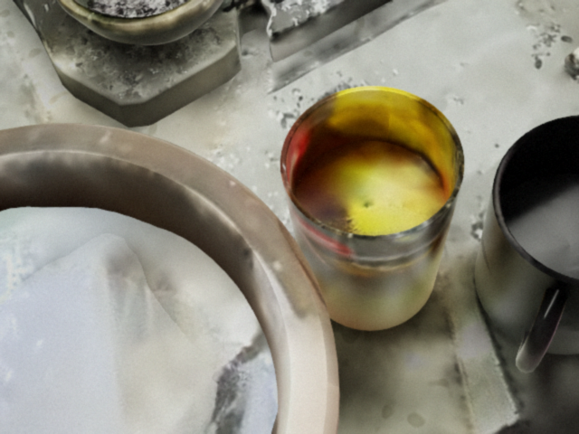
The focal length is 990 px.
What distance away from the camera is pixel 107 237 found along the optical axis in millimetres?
419

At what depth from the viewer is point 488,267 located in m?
0.439

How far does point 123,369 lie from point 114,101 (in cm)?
16.3

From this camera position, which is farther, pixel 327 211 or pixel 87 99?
pixel 87 99

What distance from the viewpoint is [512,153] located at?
413mm

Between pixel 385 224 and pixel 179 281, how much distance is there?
0.297 ft

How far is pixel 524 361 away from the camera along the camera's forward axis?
412 millimetres

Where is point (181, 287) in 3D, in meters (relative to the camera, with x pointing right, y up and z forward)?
(-0.044, -0.029, 0.405)

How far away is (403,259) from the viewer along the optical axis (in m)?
0.400

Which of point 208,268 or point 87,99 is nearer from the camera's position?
point 208,268

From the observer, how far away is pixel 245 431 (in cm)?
37.5

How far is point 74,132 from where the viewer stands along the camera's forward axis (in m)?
0.404

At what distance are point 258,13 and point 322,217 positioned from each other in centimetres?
15.9

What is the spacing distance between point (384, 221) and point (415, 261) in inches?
0.97

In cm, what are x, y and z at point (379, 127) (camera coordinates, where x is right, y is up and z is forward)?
(3.9, 3.9, 43.0)

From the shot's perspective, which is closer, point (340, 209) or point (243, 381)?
point (243, 381)

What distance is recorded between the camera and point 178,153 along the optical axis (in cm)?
39.6

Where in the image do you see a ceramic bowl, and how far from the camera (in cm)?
(182, 20), 47.1 cm
